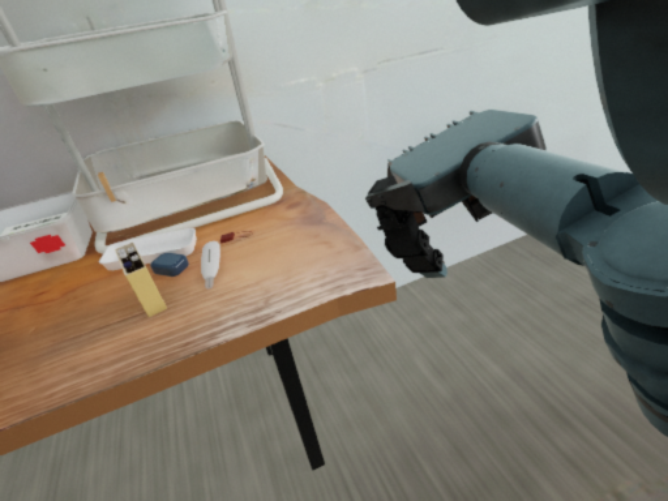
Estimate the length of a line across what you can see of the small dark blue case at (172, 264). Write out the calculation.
Physical size ≈ 7.0 cm
Edge pixels: (150, 264), (189, 264)
Size in pixels = 189 - 150 = 39 px
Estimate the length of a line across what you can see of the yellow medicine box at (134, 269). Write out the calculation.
Physical size ≈ 13.4 cm
Edge pixels: (123, 246), (157, 313)
Size in pixels = √((157 - 123)² + (313 - 246)²) = 75 px
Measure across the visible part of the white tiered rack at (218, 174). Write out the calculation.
Physical size ≈ 41.2 cm
Edge pixels: (56, 130), (241, 73)
Size in pixels = √((241 - 56)² + (130 - 73)²) = 194 px
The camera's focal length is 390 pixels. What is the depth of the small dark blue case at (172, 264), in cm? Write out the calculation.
Depth = focal length × physical size / size in pixels = 390 × 7.0 / 39 = 70.0 cm
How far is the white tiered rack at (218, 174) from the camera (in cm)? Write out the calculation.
Depth = focal length × physical size / size in pixels = 390 × 41.2 / 194 = 82.8 cm
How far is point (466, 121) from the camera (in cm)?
36.3
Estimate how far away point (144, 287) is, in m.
0.610
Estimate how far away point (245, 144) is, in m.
1.121
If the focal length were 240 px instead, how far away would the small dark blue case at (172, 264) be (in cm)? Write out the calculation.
Depth = focal length × physical size / size in pixels = 240 × 7.0 / 39 = 43.1 cm
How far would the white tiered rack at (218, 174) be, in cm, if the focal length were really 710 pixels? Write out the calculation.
Depth = focal length × physical size / size in pixels = 710 × 41.2 / 194 = 150.8 cm
